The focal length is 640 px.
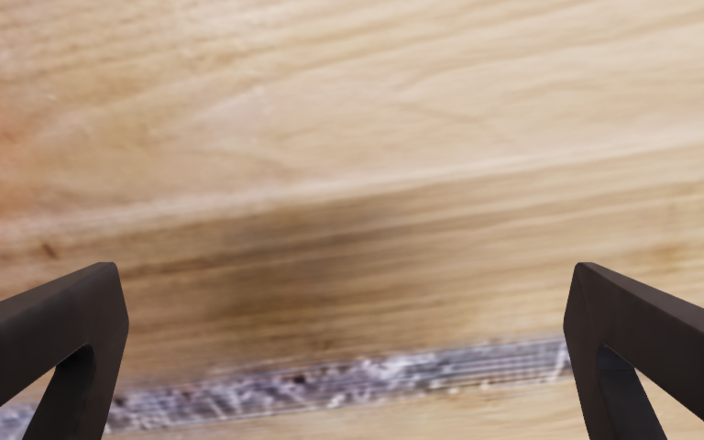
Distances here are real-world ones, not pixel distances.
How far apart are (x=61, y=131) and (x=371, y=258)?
0.098m

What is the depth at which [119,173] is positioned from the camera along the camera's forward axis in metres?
0.187

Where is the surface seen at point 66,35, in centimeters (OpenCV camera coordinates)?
(-7.5, -4.9, 16.8)

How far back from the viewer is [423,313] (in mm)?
210

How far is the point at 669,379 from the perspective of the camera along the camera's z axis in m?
0.077

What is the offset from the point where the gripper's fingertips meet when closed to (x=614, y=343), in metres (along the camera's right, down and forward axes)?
(0.039, 0.005, -0.019)

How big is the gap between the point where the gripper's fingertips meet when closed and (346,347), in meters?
0.113

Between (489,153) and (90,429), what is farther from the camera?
(489,153)

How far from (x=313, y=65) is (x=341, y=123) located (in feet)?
0.059

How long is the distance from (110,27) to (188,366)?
0.117 metres

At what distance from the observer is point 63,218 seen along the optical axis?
195mm

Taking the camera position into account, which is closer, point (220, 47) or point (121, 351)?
point (121, 351)

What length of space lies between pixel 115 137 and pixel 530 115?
117mm

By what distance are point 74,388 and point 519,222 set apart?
0.137m

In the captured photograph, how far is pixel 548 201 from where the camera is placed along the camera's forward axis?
0.621 feet

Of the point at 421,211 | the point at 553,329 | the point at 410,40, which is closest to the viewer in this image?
the point at 410,40

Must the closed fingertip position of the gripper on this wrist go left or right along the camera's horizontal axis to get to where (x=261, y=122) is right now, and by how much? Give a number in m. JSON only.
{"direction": "left", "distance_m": 0.024}

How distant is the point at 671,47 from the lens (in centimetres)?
16.6

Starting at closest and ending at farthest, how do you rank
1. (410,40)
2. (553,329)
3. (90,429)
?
(90,429), (410,40), (553,329)

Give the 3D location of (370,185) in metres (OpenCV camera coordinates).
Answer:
(0.006, -0.010, 0.188)

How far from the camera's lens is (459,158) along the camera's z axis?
0.600ft

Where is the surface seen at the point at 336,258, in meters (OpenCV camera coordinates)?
(-0.005, 0.012, 0.201)

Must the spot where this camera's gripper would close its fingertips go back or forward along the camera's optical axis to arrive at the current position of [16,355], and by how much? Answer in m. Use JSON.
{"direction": "back", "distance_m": 0.033}

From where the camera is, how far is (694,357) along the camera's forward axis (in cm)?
7.1

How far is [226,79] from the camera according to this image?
0.173 m

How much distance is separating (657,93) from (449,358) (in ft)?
0.351
